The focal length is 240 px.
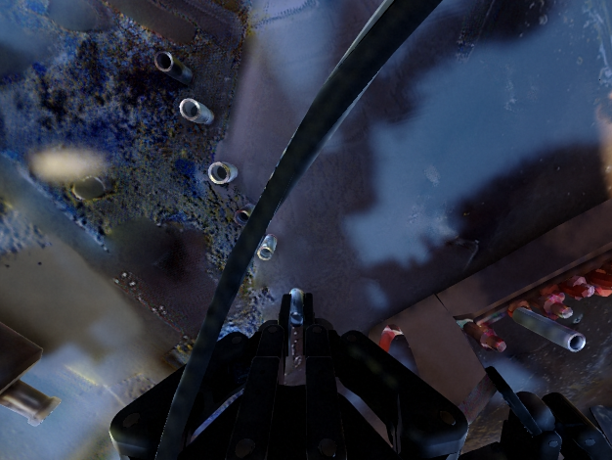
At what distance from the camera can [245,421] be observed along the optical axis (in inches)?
3.19

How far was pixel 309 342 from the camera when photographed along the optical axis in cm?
12.1

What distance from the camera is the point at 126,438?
0.081 m

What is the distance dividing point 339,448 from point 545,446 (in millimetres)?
170

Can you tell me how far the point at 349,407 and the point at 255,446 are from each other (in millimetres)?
38

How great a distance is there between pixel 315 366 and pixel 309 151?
95 mm

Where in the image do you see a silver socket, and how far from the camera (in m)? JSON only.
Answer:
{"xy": [532, 320], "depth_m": 0.160}

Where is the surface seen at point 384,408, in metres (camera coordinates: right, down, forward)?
(0.036, 0.081, 0.109)

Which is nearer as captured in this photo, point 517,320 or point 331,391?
point 331,391

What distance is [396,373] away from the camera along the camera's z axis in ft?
0.341

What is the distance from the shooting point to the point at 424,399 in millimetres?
93

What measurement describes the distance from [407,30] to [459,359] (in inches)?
8.10

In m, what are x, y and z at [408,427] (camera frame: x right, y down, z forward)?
(0.036, 0.069, 0.084)

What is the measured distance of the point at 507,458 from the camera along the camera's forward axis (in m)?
0.168

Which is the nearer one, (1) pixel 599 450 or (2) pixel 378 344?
(1) pixel 599 450

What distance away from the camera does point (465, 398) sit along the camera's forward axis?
0.148 meters

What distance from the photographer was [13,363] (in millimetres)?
223

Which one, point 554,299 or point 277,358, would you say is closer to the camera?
point 277,358
